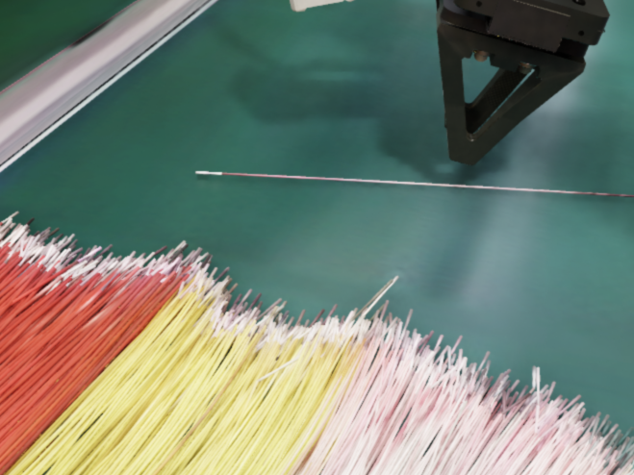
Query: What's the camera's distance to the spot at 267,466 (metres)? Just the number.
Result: 0.337
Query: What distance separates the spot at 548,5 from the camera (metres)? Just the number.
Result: 0.408
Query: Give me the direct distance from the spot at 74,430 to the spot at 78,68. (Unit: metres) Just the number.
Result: 0.325
